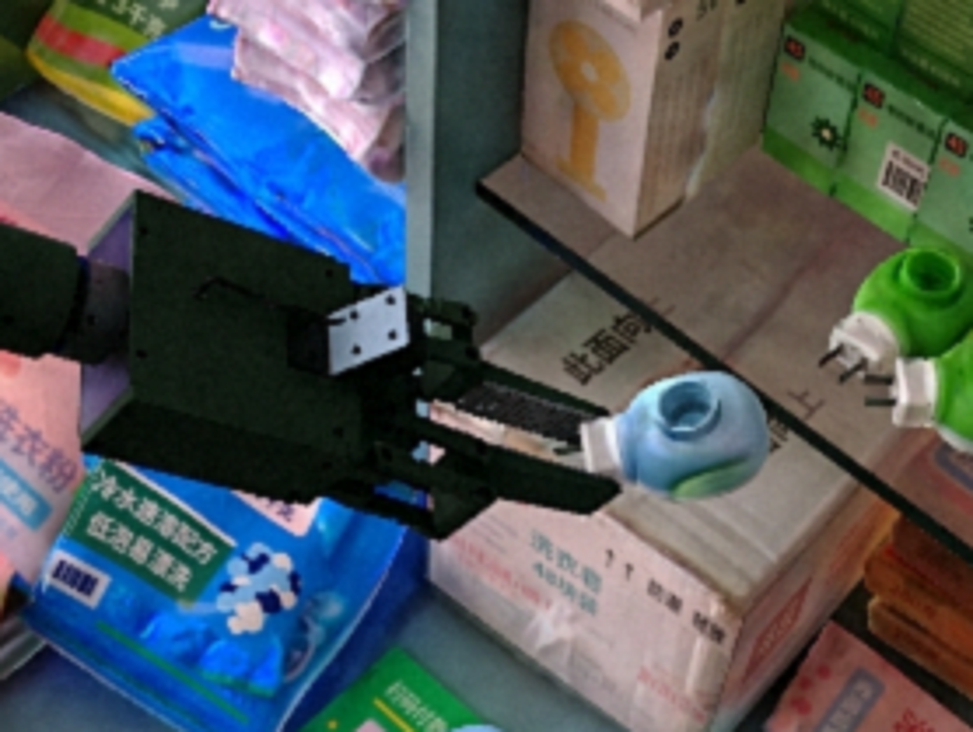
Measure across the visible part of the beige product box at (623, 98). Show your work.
Real span ~ 9.1 cm
Edge pixels: (525, 94), (713, 103)
Apparent span = sqrt((713 - 525)**2 + (103 - 94)**2) = 188 px
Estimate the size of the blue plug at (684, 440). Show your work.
Real span ~ 7.8 cm
Edge pixels: (589, 472), (765, 414)
Apparent span = sqrt((765 - 589)**2 + (472 - 414)**2) = 185 px
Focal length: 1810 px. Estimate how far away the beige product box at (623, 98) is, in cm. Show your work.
Depth = focal length * real span / apparent span = 1810 * 9.1 / 188 = 87.6 cm
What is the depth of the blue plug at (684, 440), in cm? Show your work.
Depth = focal length * real span / apparent span = 1810 * 7.8 / 185 = 76.3 cm
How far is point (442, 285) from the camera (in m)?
0.923
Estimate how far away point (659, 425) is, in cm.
76.0
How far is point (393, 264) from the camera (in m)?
1.017
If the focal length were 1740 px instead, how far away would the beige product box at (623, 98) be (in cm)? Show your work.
Depth = focal length * real span / apparent span = 1740 * 9.1 / 188 = 84.2 cm
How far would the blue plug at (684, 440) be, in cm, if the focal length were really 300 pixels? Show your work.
Depth = focal length * real span / apparent span = 300 * 7.8 / 185 = 12.6 cm
